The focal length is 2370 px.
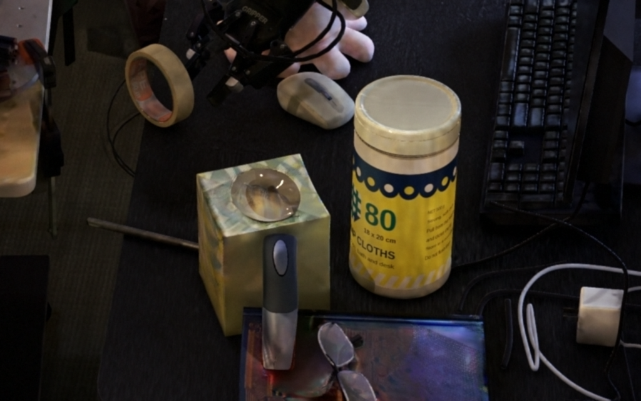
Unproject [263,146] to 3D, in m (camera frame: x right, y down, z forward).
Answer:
(-0.065, -0.061, 2.685)

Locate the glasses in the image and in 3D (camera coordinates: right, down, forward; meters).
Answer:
(350, 386), at (0.029, 0.178, 2.258)

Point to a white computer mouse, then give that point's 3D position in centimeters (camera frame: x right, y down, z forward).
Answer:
(313, 88), at (-0.8, -12.9, 272.5)

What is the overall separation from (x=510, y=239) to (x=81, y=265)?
4.098ft

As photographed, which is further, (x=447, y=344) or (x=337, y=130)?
(x=337, y=130)

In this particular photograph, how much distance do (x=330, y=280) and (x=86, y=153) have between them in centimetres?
147.6

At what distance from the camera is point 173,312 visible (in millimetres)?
2444

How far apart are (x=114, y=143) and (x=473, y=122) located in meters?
1.298

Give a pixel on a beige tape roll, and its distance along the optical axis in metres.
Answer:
(141, 83), 2.725 metres

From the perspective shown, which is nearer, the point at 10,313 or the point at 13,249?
the point at 10,313

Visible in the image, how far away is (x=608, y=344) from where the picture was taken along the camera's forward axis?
241.7cm

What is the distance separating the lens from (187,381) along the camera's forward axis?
2.359m

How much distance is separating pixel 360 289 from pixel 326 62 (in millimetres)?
393

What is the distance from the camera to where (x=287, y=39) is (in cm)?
277.7

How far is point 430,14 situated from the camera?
115.06 inches

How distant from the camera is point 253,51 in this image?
267.1 centimetres

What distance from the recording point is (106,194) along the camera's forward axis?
12.527ft

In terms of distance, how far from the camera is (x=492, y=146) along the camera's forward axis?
2.647 metres

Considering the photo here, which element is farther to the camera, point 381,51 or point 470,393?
point 381,51

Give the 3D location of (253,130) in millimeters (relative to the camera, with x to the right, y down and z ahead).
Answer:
(-76, -81, 2711)
